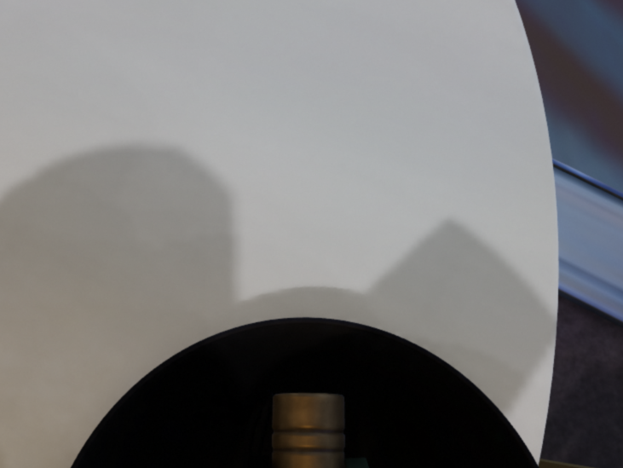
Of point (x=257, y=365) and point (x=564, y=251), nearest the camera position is point (x=257, y=365).
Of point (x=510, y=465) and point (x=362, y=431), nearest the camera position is point (x=510, y=465).
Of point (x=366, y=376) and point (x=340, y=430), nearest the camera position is point (x=340, y=430).
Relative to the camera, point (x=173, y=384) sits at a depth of 9 in.
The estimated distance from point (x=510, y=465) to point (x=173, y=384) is 5 in.
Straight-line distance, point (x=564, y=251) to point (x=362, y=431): 37 in.
